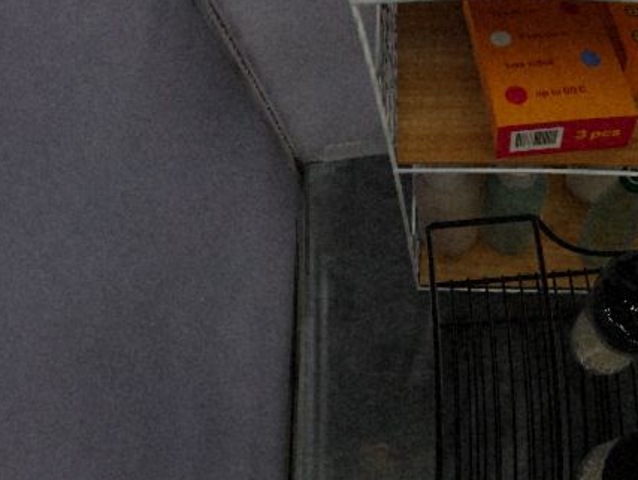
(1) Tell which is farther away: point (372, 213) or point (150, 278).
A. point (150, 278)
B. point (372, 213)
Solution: B
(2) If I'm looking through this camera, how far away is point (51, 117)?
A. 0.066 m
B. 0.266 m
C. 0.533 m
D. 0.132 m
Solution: B
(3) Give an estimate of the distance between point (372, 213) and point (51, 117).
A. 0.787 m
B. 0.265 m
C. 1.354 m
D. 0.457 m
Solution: D
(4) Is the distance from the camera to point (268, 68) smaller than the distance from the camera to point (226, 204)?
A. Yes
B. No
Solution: B
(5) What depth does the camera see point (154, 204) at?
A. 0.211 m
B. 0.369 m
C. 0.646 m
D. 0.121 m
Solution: B
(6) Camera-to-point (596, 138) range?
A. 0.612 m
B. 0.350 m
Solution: B
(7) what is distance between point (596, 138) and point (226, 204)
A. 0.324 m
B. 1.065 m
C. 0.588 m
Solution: A
